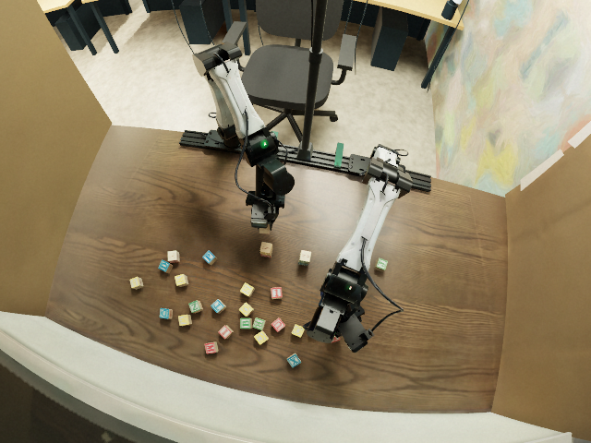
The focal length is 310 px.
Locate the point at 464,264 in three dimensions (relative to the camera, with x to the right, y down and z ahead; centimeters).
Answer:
(57.1, 14.5, 92.5)

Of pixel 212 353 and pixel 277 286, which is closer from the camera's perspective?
pixel 212 353

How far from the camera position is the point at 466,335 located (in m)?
0.84

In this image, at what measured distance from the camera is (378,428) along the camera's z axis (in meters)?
0.60

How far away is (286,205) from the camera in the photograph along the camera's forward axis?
976 mm

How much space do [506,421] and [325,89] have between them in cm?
161.0

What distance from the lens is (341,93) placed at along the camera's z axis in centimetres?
208.0

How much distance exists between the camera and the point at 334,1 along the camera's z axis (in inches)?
49.80

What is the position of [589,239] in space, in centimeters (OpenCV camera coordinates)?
(78.5, 4.8, 55.0)

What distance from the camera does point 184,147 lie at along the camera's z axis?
1.04 meters

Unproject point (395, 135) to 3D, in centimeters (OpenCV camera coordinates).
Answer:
(68.7, -59.2, 197.2)

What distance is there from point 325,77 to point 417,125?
0.88m

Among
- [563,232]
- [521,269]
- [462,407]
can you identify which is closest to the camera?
[563,232]

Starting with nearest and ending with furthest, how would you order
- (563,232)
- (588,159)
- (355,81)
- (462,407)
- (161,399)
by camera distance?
(161,399)
(588,159)
(563,232)
(462,407)
(355,81)

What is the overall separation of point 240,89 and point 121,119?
1850 millimetres

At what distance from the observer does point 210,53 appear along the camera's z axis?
2.101ft

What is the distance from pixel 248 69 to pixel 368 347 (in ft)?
4.78

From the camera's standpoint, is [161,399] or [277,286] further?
[277,286]

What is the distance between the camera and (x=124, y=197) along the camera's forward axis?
972 millimetres

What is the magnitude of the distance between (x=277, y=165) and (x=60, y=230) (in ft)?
2.77

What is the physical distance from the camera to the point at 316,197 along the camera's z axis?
3.245 ft

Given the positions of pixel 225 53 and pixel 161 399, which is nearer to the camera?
pixel 161 399

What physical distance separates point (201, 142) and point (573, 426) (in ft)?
4.67
